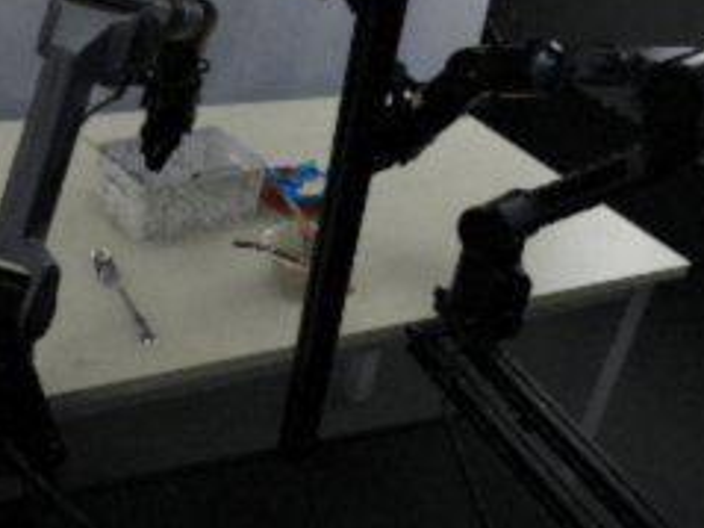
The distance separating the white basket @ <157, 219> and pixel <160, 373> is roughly 29.4 cm.
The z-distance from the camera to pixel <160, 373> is 112.7 cm.
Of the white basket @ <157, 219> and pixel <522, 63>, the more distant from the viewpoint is the white basket @ <157, 219>.
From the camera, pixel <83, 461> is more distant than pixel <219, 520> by 104.9 cm.
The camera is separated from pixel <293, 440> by 106.3 cm.
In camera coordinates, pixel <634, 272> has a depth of 154.1 cm.
